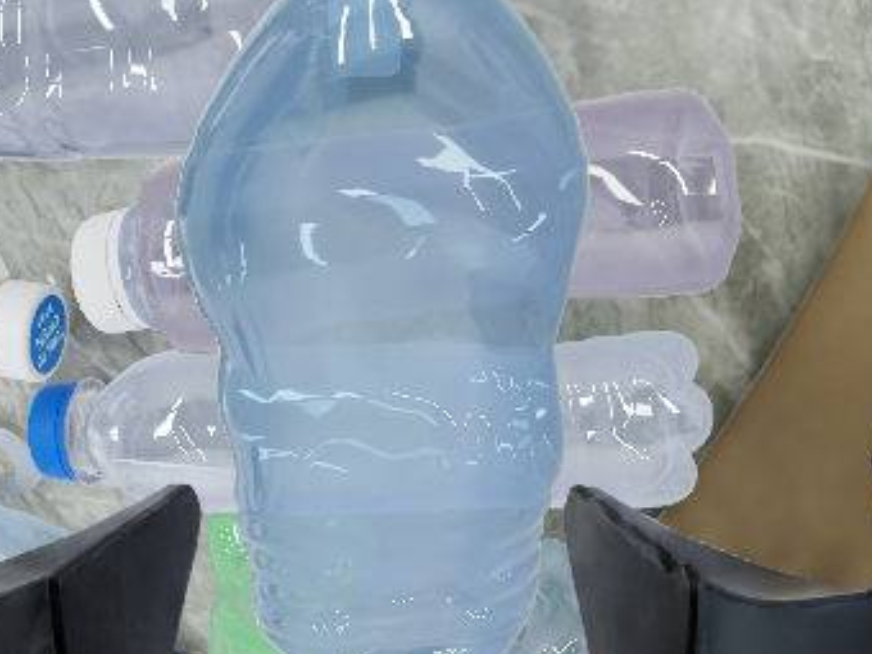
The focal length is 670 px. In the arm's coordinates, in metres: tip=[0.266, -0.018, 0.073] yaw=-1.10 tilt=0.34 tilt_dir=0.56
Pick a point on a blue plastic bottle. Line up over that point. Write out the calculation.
Blue plastic bottle: at (334, 257)
Where the gripper would land: (388, 414)
Error right in the picture ≈ -0.008 m
Error up in the picture ≈ 0.051 m
Picture right, in the arm's axes = (cos(yaw), sin(yaw)) = (cos(-1.10), sin(-1.10)) = (0.454, -0.891)
Picture up, in the arm's axes = (-sin(yaw), cos(yaw)) = (0.891, 0.454)
Move = error right * picture right + error up * picture up = -0.008 * (0.454, -0.891) + 0.051 * (0.891, 0.454) = (0.042, 0.030) m
Goal = tip + move = (0.266, -0.018) + (0.042, 0.030) = (0.308, 0.012) m
Distance to move = sqrt(0.042^2 + 0.030^2) = 0.052 m
Lined up before moving (within 0.02 m)? 0.052 >= 0.02, so no
